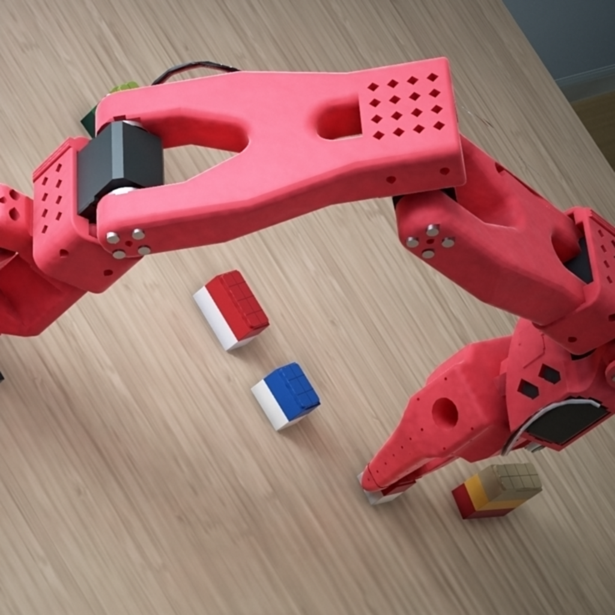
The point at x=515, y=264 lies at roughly 867 millimetres from the camera.
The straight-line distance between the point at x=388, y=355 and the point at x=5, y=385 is 250 millimetres.
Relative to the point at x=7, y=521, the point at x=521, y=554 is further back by 208 millimetres.
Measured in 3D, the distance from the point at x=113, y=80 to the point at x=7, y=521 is 281 millimetres.
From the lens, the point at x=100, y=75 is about 1084 millimetres away.
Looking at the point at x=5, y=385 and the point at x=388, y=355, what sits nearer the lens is the point at x=5, y=385.
